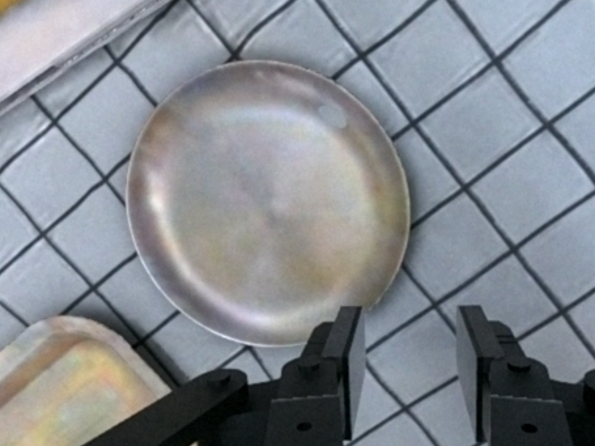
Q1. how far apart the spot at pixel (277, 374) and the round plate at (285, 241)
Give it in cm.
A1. Estimated: 7.4 centimetres.

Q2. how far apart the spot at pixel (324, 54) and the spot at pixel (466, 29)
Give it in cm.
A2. Estimated: 6.4 centimetres.

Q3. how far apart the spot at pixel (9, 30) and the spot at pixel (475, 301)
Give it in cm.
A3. Estimated: 25.2 centimetres.

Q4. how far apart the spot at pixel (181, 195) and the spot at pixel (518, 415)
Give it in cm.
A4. Estimated: 21.3 centimetres.

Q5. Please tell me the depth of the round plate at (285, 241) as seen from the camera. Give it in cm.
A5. The depth is 25.5 centimetres.

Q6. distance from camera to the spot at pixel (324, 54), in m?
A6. It's 0.227 metres away.

